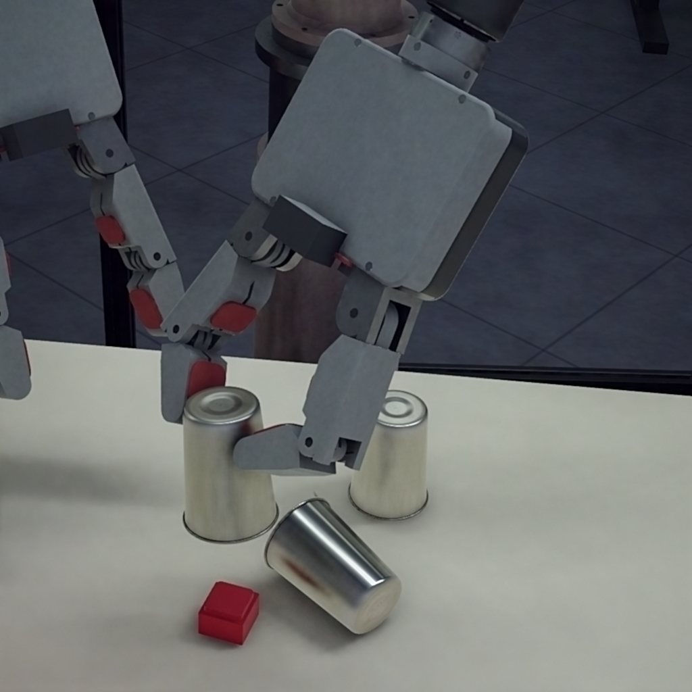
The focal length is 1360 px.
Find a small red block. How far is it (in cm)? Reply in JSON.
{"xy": [224, 609], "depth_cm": 89.0}
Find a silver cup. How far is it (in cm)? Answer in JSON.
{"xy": [209, 515], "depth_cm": 82.9}
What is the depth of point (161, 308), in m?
0.946
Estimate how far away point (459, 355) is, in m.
2.548
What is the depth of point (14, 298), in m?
2.629
